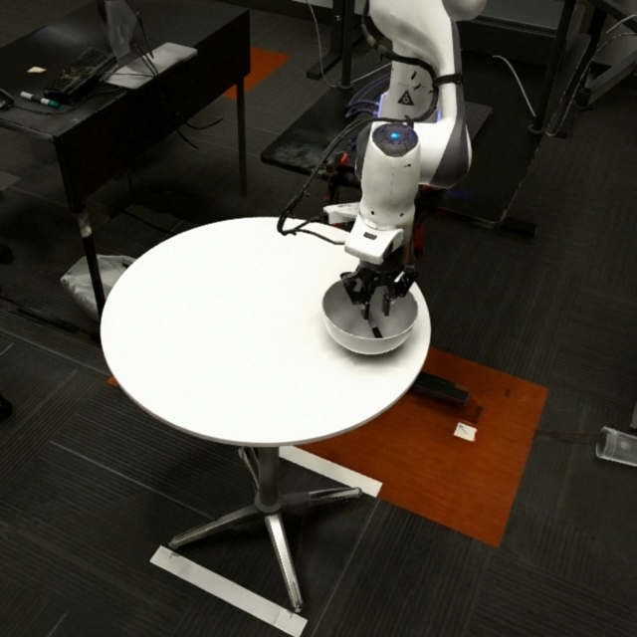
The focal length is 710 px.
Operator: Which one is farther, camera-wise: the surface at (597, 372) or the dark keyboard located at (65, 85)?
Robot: The more distant is the surface at (597, 372).
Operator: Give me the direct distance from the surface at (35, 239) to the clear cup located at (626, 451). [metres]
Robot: Best guess: 2.13 m.
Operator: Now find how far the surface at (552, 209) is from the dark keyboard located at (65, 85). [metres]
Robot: The distance is about 1.96 m.
